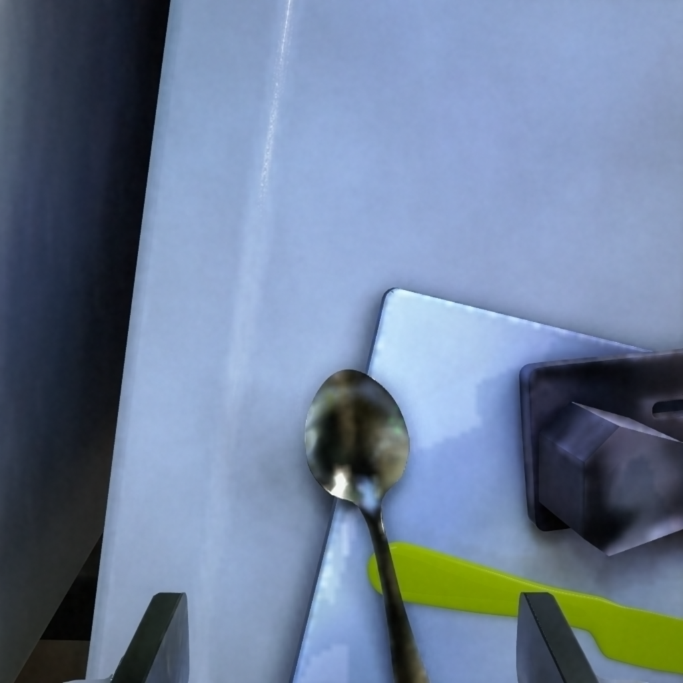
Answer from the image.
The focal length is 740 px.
> I need to know: is the black holder located at (595,417) nearer the camera than point (12,352) is?
yes
> Need the closer of point (117,330) and point (553,58) to the camera.
point (553,58)
> farther from camera: point (9,655) than point (190,62)?
yes
> How much is the distance from the metal spoon located at (341,453) to point (489,303)? No need to be exact.
8cm
> Give me the range from the camera to the metal spoon located at (341,453). No need to be exact.
26cm
> Determine whether point (489,303) is positioned at a distance of less than 20cm from the camera.
no
